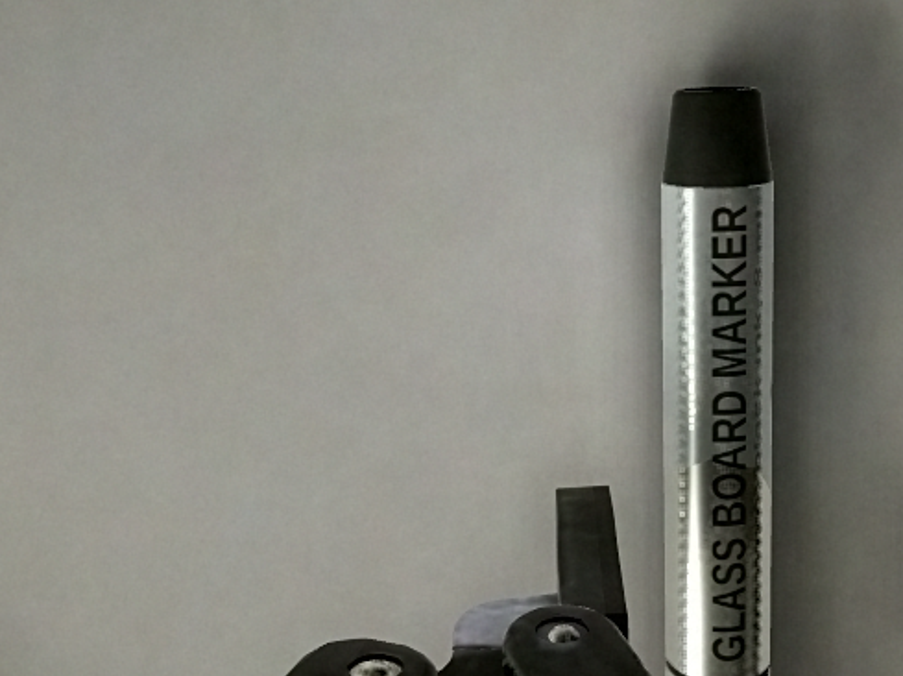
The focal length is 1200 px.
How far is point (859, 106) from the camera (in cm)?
17.1
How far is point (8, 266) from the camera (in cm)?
17.7
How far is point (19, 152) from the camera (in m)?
0.17
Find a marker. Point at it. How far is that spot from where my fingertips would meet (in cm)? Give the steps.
Where the fingertips would meet: pixel (759, 544), depth ≈ 16.6 cm
Marker: pixel (702, 593), depth ≈ 16.9 cm
Forward = object depth − fingertip depth = 16.9 − 16.6 = 0.3 cm
Right of the fingertips ≈ -0.7 cm
Down from the fingertips ≈ 0.8 cm
Distance = √(forward² + right² + down²) = √(0.3² + (-0.7)² + 0.8²) = 1.1 cm
